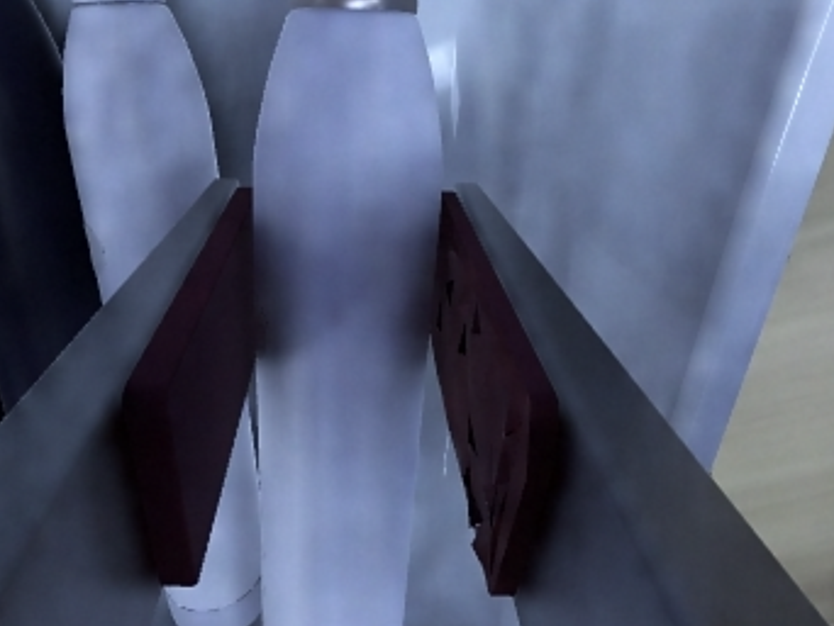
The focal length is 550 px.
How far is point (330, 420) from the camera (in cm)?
6.8
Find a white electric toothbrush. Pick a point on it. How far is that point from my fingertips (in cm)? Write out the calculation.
Where the fingertips would meet: at (344, 256), depth ≈ 8.0 cm
White electric toothbrush: at (371, 315), depth ≈ 6.3 cm
Forward = object depth − fingertip depth = 6.3 − 8.0 = -1.7 cm
Right of the fingertips ≈ 0.3 cm
Down from the fingertips ≈ 0.7 cm
Straight-line distance = √(forward² + right² + down²) = √((-1.7)² + 0.3² + 0.7²) = 1.9 cm
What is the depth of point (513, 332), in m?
0.044
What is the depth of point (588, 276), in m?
0.077
